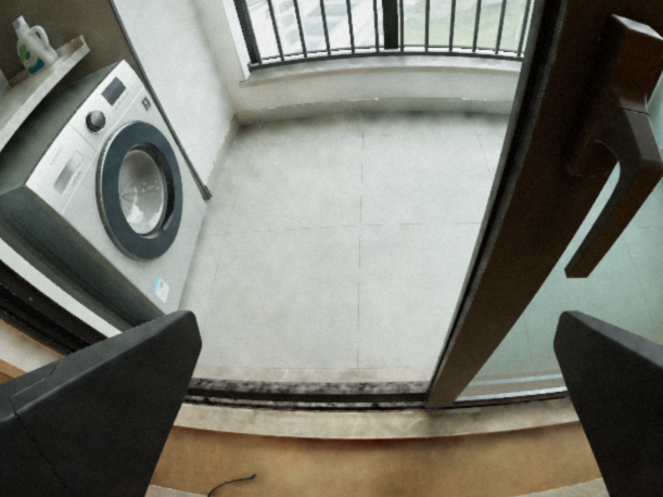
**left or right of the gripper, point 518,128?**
right

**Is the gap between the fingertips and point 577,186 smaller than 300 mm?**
Yes

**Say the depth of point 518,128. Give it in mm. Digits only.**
231

